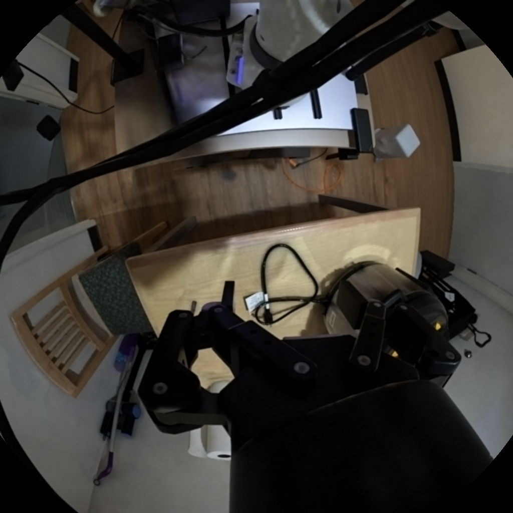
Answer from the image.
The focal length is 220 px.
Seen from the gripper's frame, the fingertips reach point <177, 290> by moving 22 cm left, 18 cm down and 35 cm forward.
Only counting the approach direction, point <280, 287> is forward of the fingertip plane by 36 cm.
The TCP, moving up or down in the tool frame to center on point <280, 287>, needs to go 18 cm down.
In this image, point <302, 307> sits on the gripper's right.
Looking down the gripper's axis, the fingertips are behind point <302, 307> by 36 cm.
